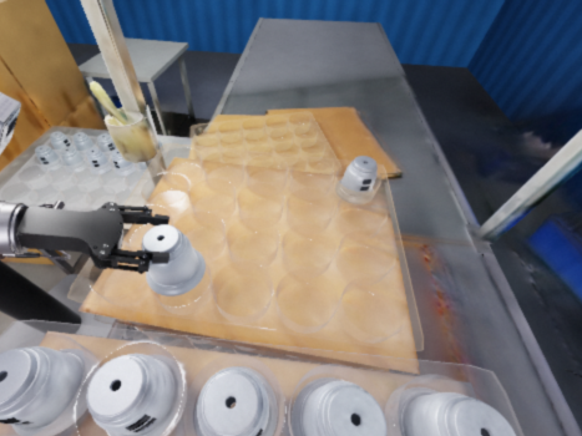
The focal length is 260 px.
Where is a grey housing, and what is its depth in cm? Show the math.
Position in the image: (190, 268)
Edges: (168, 225), (179, 295)
Size in the image = √((179 − 168)² + (295 − 225)²) = 71 px
Real size ≈ 10.3 cm
Depth = focal length × real size ÷ size in the image = 260 × 10.3 ÷ 71 = 37.7 cm
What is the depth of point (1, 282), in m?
0.840
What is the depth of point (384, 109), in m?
1.389
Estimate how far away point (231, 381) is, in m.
0.235
